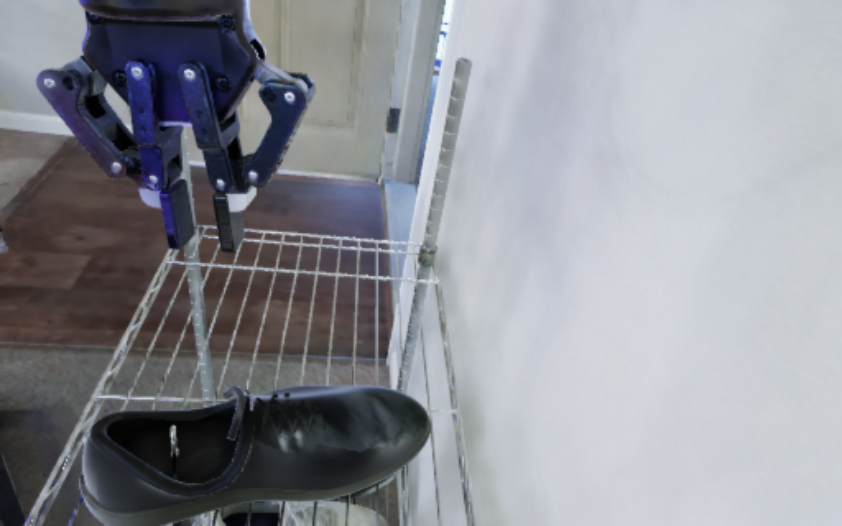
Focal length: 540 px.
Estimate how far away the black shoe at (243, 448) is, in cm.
47.1
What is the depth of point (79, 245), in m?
1.640
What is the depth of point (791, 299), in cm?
23.2
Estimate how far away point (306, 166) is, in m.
2.080
